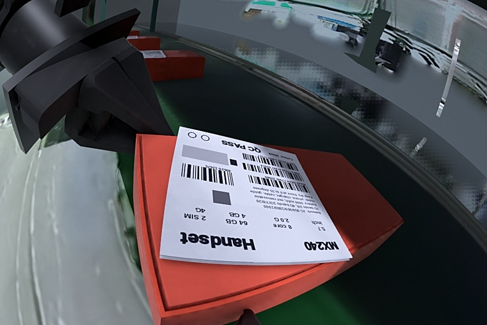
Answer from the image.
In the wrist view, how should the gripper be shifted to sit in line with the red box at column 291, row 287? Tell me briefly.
About 0.019 m to the right and 0.014 m up.
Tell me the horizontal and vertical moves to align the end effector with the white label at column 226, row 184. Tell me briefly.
0.009 m to the left and 0.056 m up should do it.
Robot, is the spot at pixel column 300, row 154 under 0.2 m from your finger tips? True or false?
true
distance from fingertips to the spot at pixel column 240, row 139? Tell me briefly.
0.225 m.
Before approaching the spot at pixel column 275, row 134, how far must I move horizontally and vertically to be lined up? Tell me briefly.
It needs 0.038 m to the right and 0.108 m up.
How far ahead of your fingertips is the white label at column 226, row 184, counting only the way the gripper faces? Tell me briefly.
0.019 m in the pointing direction.
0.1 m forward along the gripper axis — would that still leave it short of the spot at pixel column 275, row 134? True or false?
true
